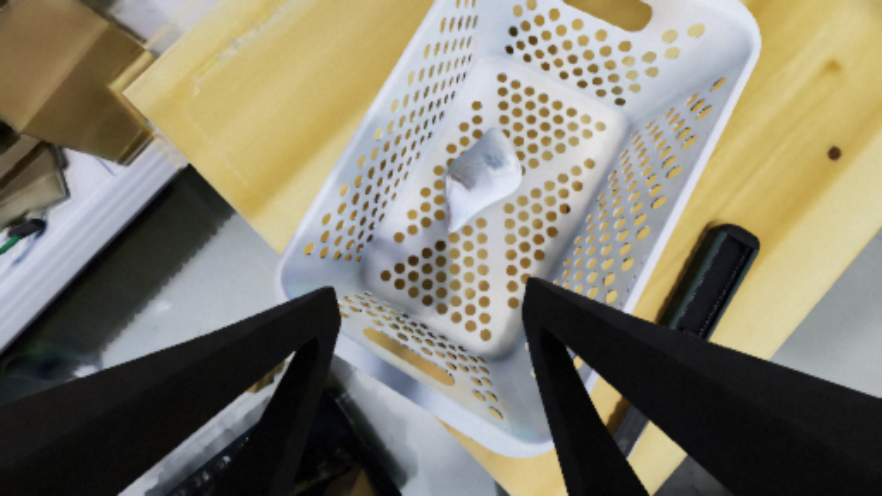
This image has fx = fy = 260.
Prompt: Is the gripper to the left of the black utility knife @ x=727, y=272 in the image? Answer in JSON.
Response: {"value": true}

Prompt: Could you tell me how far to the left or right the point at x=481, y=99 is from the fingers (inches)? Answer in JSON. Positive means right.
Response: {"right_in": 1.6}

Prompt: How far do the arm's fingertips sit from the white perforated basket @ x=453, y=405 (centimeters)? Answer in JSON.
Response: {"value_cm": 8.5}

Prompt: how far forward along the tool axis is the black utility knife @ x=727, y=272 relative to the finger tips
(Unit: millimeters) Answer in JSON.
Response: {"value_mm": 114}

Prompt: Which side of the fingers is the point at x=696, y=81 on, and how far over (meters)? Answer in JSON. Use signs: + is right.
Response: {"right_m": 0.174}

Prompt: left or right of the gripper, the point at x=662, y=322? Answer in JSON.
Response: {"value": "right"}

